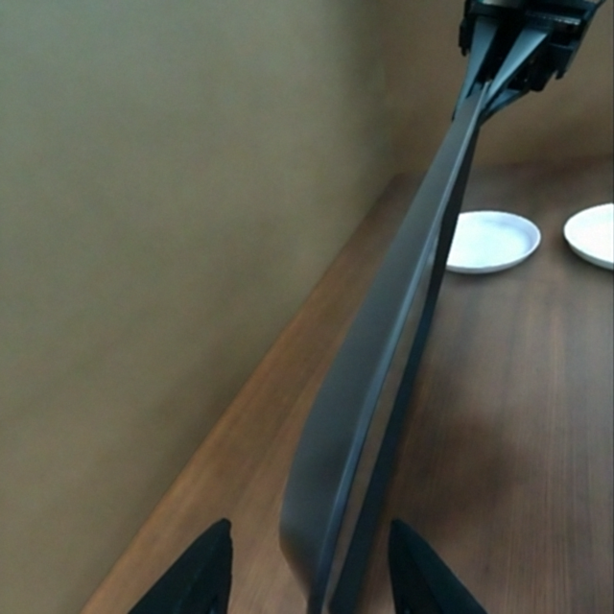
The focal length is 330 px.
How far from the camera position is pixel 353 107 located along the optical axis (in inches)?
27.81

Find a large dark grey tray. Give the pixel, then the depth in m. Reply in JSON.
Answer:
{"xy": [331, 551], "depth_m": 0.067}

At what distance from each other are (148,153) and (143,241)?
89mm

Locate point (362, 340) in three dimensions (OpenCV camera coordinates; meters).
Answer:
(0.016, 0.010, 0.099)

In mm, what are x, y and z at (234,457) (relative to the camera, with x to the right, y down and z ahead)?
(-89, 184, 405)

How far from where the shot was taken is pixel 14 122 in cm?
24.7

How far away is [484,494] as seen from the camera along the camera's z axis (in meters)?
0.307

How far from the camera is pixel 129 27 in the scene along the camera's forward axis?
0.309m

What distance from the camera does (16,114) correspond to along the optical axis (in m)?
0.248

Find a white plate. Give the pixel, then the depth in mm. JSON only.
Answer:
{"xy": [487, 247], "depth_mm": 577}

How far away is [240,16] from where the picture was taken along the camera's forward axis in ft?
1.381

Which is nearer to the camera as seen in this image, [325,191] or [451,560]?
[451,560]

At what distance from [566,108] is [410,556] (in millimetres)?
970

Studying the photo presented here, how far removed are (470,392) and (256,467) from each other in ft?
0.873

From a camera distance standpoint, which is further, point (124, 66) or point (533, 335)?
point (533, 335)

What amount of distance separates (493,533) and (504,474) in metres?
0.055

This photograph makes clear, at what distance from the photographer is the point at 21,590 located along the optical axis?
0.913 ft

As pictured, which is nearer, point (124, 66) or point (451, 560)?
point (451, 560)

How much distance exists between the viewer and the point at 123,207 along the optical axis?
32.0cm
